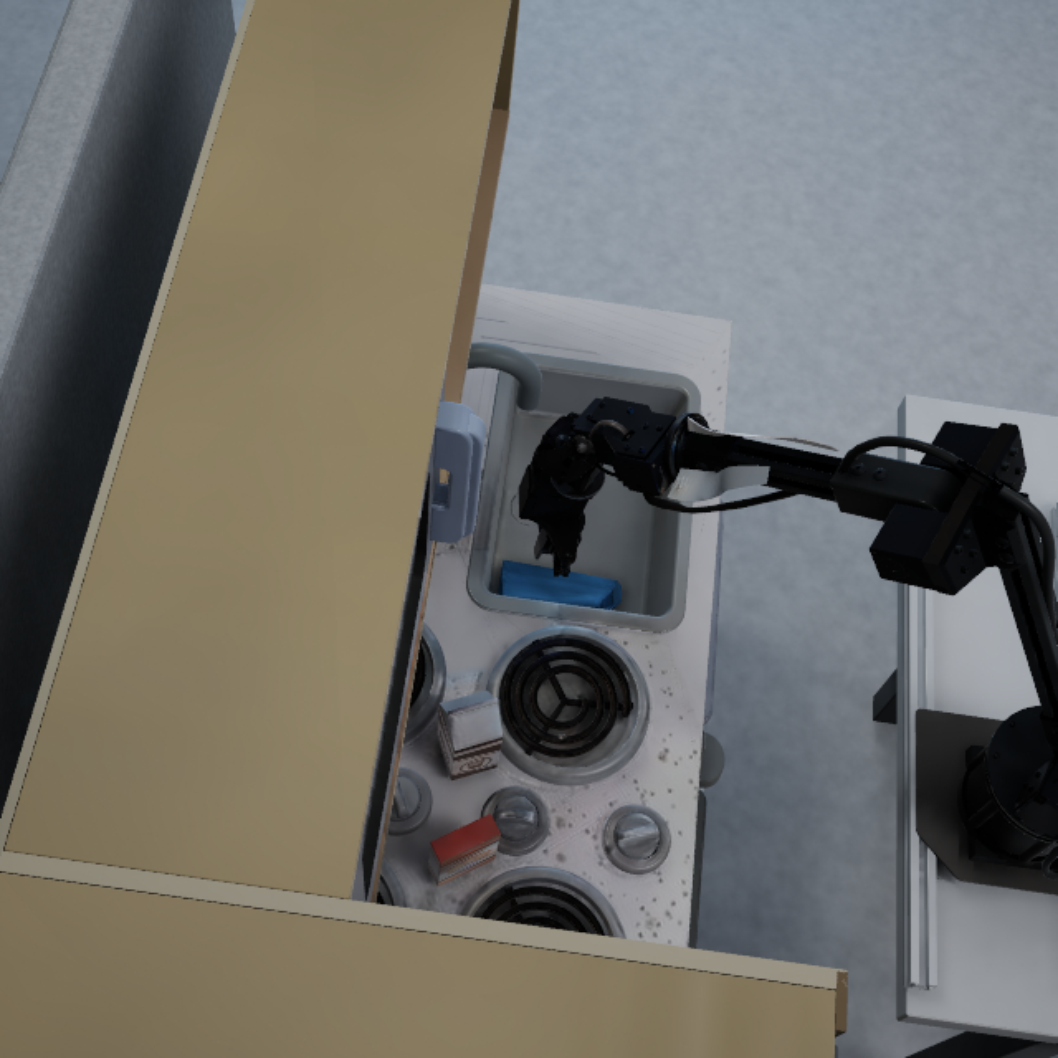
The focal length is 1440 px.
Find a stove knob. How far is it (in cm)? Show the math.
Pixel: (642, 830)
Opposite edges: (613, 836), (659, 836)
Span in the image = 659 − 613 = 46 px
True span ≈ 3.6 cm
Distance from the camera = focal length × true span ÷ span in the image = 1440 × 3.6 ÷ 46 = 112.7 cm
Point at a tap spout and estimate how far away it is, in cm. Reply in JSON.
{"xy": [524, 374], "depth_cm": 110.7}
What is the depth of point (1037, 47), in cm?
242.7
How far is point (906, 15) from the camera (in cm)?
243.6
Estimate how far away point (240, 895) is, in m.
0.640
